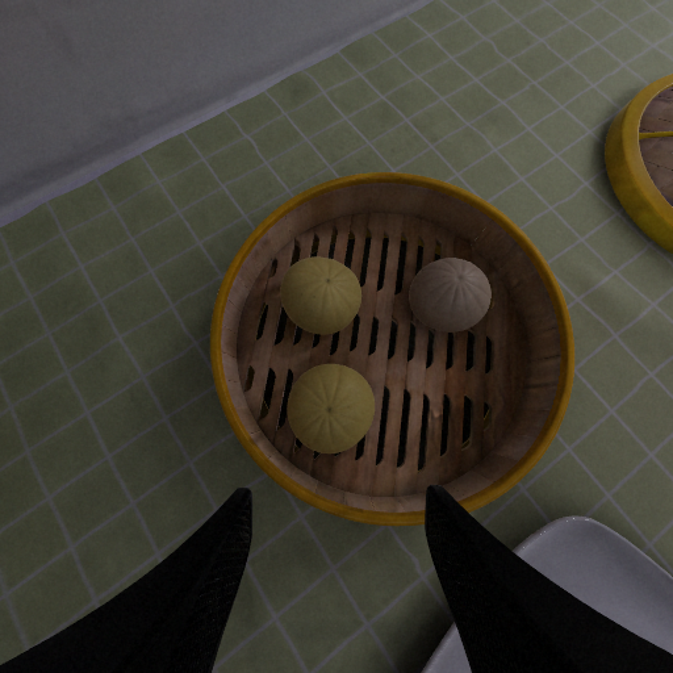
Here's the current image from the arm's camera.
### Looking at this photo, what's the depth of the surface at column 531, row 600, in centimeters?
6.1 centimeters.

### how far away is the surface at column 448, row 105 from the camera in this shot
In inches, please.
11.5 inches.

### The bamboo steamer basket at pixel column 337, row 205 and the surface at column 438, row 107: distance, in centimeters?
18.3 centimeters.

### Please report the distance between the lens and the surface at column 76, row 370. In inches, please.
9.1 inches.

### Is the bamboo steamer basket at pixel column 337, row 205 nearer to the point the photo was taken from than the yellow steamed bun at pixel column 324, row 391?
Nope.

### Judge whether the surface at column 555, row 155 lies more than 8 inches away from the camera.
Yep.

